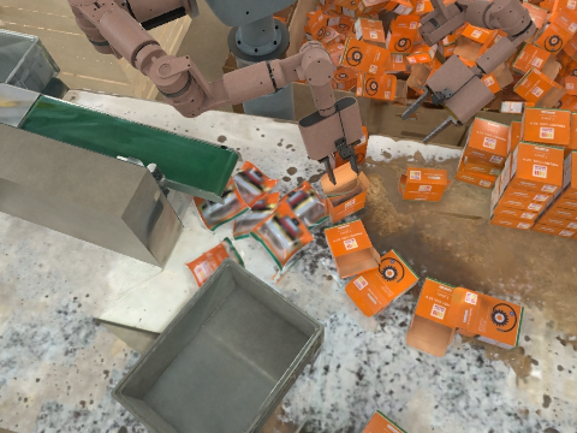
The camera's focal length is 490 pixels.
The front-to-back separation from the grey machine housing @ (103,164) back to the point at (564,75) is 0.9 m.
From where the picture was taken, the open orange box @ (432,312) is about 1.2 m away.
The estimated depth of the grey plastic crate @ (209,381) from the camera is 1.2 m.
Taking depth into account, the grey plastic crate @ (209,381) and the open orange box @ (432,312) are 0.6 m apart.
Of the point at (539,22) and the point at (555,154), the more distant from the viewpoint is the point at (539,22).
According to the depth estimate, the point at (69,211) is 1.2 m from the camera.
